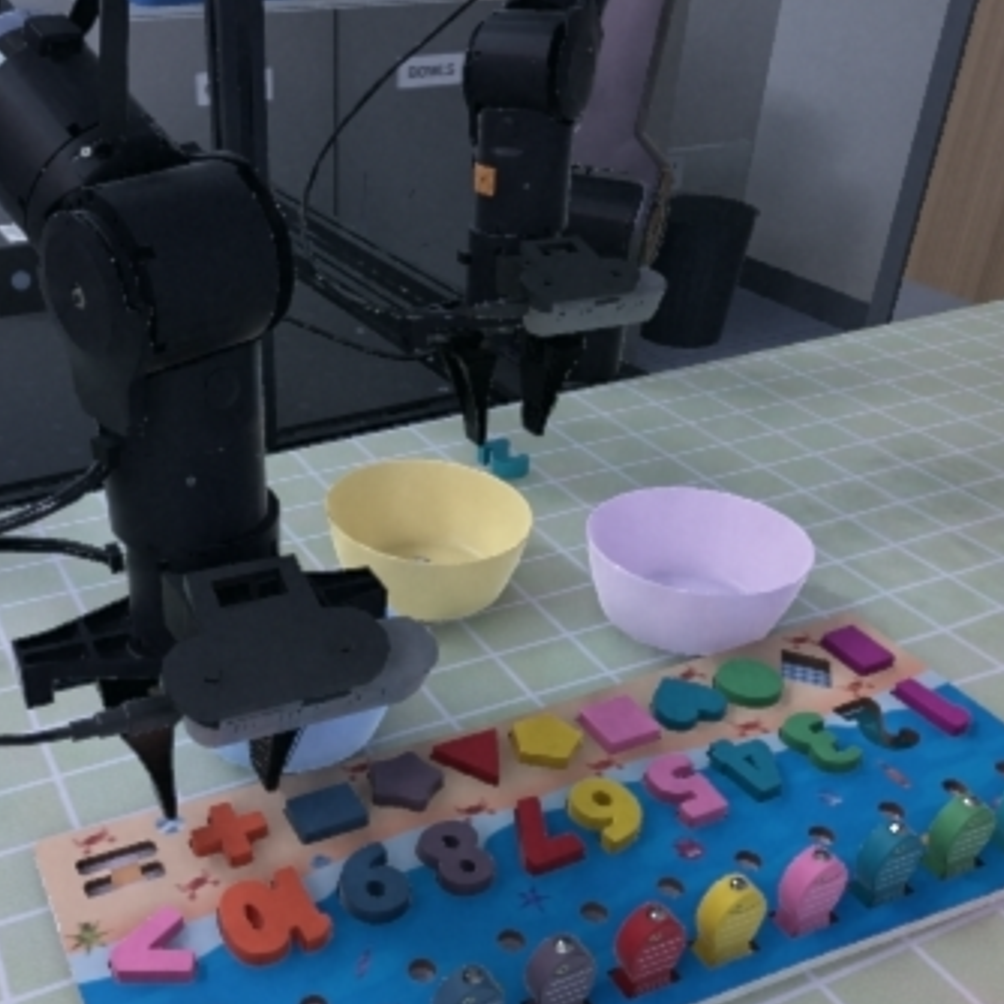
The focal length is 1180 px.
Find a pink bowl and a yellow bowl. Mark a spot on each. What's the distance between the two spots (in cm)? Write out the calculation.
Pink bowl: pixel (653, 575), depth ≈ 69.3 cm
Yellow bowl: pixel (458, 527), depth ≈ 71.9 cm
Gap across the image ≈ 11.6 cm
Depth gap = 71.9 − 69.3 = 2.6 cm
Total distance = √(gap across the image² + depth gap²) = √(11.6² + 2.6²) = 11.9 cm
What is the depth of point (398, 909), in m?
0.47
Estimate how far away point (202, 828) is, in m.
0.50
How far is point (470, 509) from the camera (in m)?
0.71
